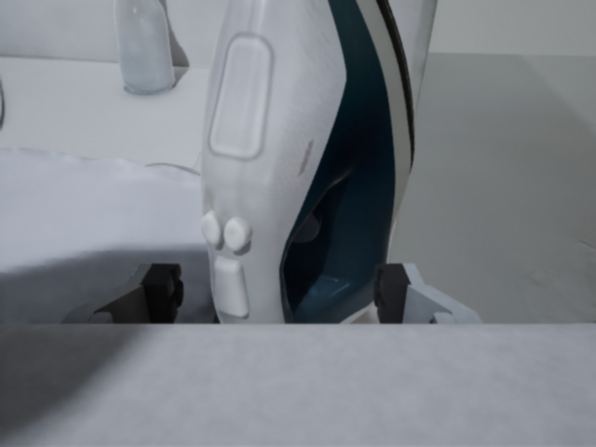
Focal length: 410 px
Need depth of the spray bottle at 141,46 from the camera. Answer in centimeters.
53.3 centimeters
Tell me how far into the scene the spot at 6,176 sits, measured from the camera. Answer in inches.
13.9 inches
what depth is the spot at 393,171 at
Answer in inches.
8.1 inches
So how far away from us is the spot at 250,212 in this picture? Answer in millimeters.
144 millimeters
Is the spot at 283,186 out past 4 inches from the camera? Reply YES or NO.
YES
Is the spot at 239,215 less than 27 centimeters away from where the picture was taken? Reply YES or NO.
YES
